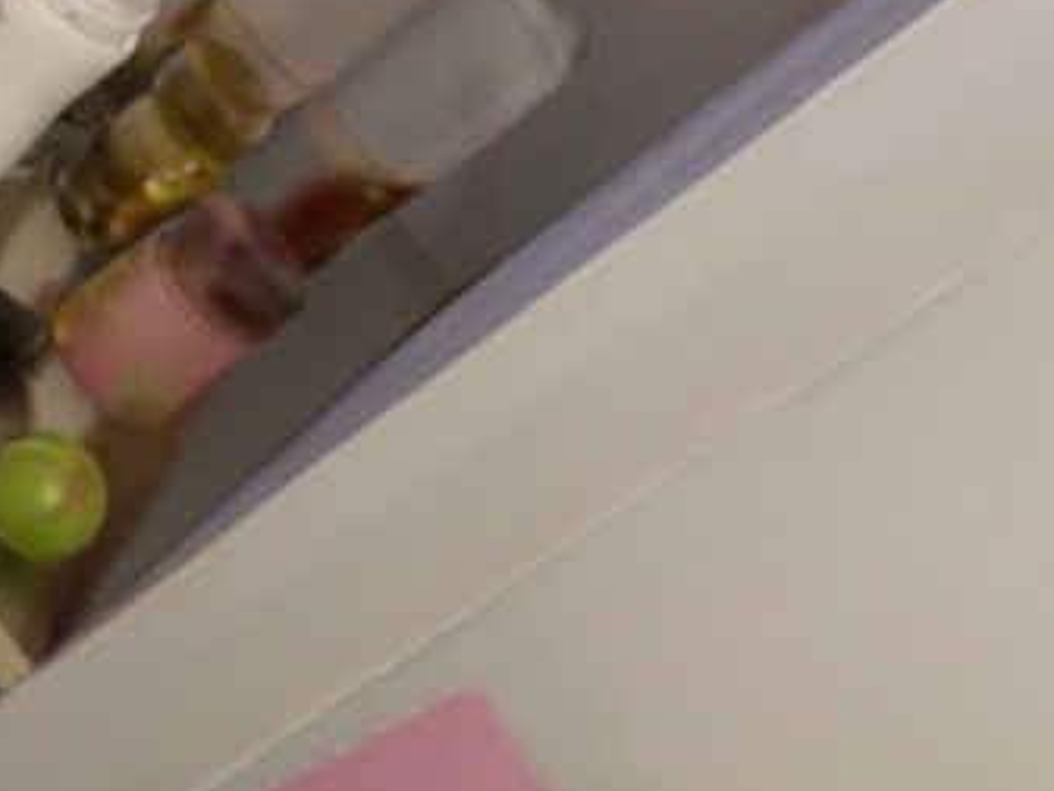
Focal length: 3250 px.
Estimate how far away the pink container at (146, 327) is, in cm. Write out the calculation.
Real size ≈ 5.6 cm
Endpoints: (103, 268), (194, 391)
Size in the image = √((194 − 103)² + (391 − 268)²) = 153 px
Distance from the camera = focal length × real size ÷ size in the image = 3250 × 5.6 ÷ 153 = 119.0 cm
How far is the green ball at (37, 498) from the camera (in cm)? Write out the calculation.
Real size ≈ 4.3 cm
Endpoints: (0, 536), (87, 449)
Size in the image = √((87 − 0)² + (536 − 449)²) = 123 px
Distance from the camera = focal length × real size ÷ size in the image = 3250 × 4.3 ÷ 123 = 113.6 cm
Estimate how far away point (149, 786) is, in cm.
108.0
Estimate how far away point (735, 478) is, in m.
0.958
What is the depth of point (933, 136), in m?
0.900
